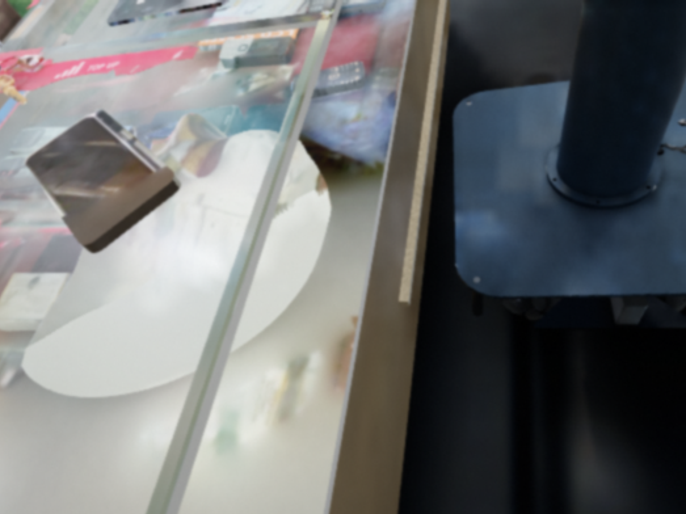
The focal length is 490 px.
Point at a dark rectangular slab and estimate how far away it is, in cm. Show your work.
Position in the image: (104, 155)
Edges: (56, 209), (144, 144)
Apparent size = sqrt((144 - 56)^2 + (209 - 144)^2) = 109 px
True size ≈ 8.9 cm
Distance = focal length * true size / apparent size = 490 * 8.9 / 109 = 40.0 cm
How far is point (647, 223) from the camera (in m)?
0.834
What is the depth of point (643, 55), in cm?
64.2
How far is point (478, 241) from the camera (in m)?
0.894
